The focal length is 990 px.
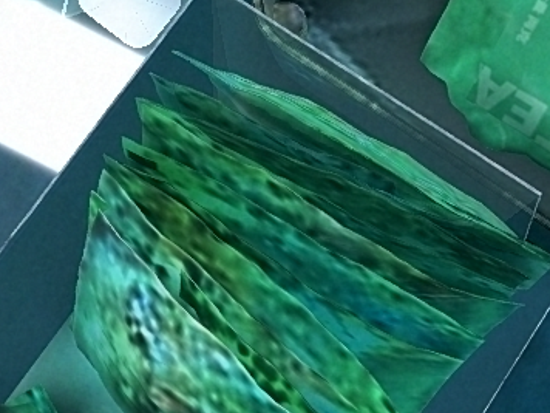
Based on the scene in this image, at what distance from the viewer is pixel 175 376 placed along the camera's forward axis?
0.24 metres

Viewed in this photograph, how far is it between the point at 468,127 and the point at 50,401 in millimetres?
154

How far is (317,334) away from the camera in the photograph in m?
0.22

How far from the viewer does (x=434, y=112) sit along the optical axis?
0.31 m

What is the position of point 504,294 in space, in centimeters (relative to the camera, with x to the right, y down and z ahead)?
(5.2, 2.0, 22.8)

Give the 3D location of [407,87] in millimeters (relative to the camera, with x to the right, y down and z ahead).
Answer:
(41, -37, 313)

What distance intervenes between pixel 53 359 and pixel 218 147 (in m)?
0.11

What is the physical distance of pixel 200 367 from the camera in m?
0.23

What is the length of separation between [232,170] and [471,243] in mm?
59

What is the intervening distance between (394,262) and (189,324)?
0.05 meters

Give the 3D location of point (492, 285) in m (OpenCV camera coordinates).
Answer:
(0.049, 0.018, 0.225)

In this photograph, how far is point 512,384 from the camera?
0.30m

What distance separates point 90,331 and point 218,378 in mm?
54

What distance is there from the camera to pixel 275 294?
225 mm

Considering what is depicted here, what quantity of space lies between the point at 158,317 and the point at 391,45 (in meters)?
0.13

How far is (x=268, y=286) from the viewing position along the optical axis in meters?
0.22

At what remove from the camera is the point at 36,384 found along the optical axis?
302 mm

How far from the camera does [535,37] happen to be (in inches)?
11.56
